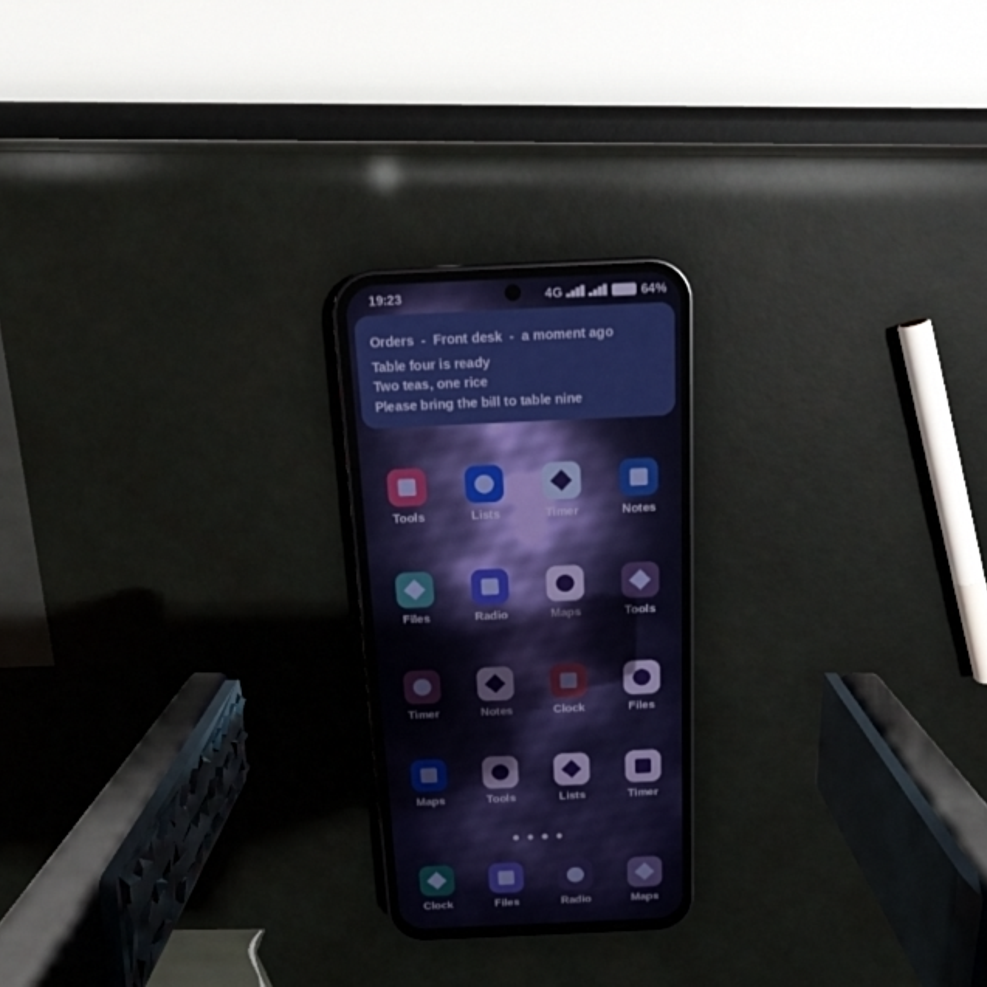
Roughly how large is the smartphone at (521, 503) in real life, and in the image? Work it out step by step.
Physical size ≈ 16.3 cm
Edges: (511, 262), (541, 935)
Size in pixels = √((541 − 511)² + (935 − 262)²) = 674 px
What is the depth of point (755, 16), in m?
0.24
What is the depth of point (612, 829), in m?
0.24
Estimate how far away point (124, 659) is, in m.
0.24
